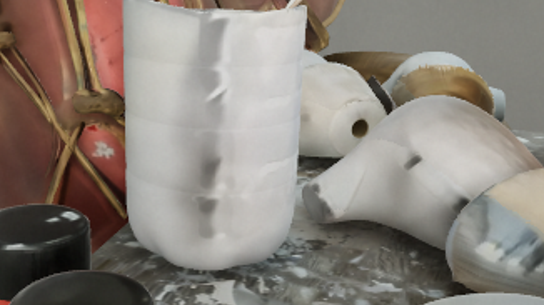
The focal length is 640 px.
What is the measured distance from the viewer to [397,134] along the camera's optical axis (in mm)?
387

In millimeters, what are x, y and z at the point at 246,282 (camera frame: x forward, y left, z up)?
(340, 14, -69)

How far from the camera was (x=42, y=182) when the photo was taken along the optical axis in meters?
0.580

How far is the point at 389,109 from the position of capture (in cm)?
57.1

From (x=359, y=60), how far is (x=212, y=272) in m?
0.966

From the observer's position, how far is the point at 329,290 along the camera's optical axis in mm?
338

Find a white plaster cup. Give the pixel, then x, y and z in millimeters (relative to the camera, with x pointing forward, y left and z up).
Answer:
(189,87), at (308, 40, 31)

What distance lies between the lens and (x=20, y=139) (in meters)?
0.577

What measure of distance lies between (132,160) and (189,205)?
1.66 inches

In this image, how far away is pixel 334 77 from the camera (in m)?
0.522

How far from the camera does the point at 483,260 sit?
1.031ft

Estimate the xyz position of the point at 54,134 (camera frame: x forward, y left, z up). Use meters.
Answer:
(0.565, 0.196, 0.016)

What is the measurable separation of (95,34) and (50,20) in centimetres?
4.1

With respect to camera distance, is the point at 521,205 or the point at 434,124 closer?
the point at 521,205

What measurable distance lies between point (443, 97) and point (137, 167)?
0.629ft

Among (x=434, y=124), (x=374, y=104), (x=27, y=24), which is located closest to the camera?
(x=434, y=124)

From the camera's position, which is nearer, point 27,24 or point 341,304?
point 341,304

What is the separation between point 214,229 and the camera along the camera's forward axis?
1.079ft
